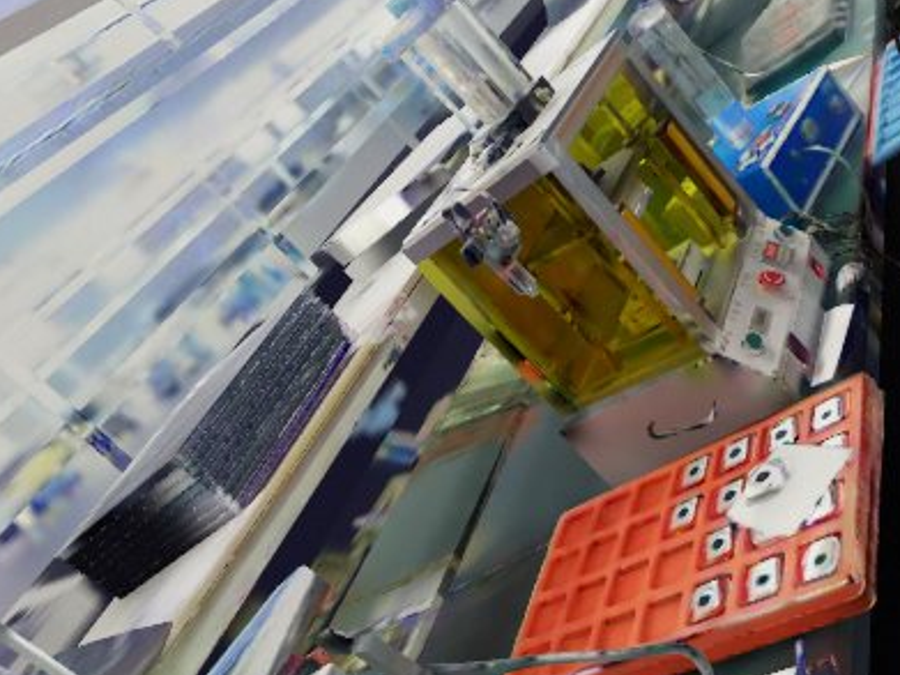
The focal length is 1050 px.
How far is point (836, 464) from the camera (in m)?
1.173
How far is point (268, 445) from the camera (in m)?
1.205
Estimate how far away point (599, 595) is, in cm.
133.0
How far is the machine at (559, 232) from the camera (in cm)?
153.6
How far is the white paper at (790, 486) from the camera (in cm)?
127.1
